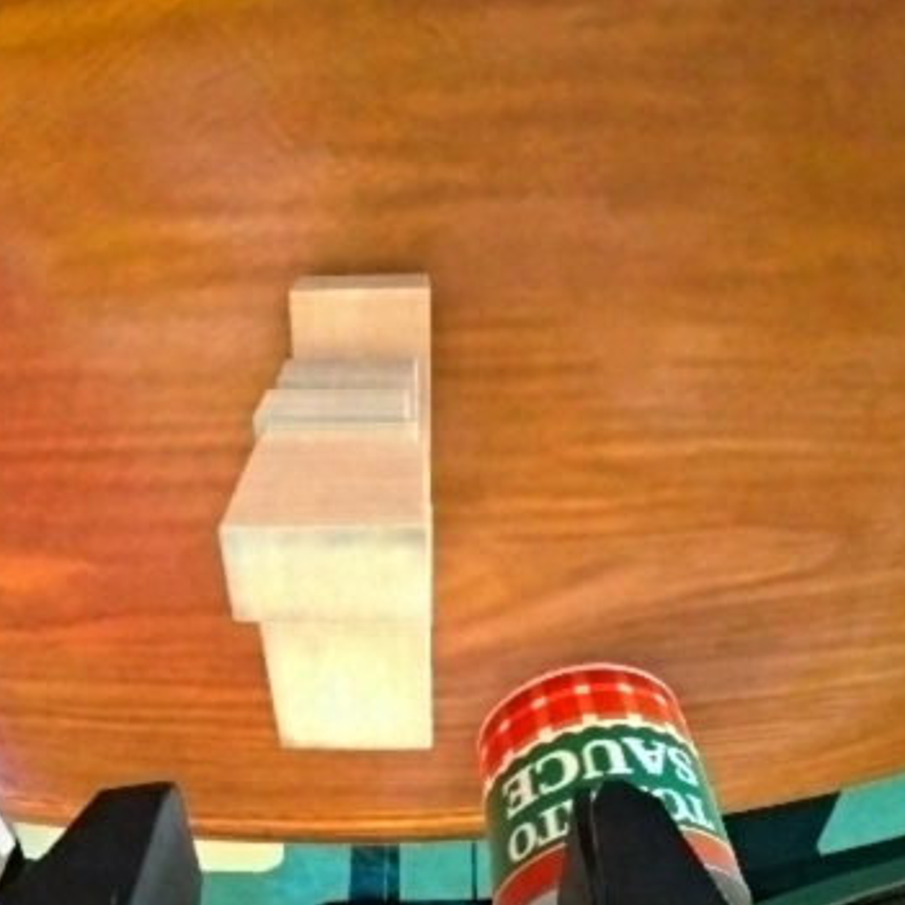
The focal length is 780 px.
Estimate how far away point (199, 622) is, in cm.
21.9
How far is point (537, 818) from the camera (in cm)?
18.2
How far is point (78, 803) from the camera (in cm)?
25.5
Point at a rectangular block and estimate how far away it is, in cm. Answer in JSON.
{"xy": [297, 372], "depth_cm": 16.3}
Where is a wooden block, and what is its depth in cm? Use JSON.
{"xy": [318, 524], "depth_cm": 10.6}
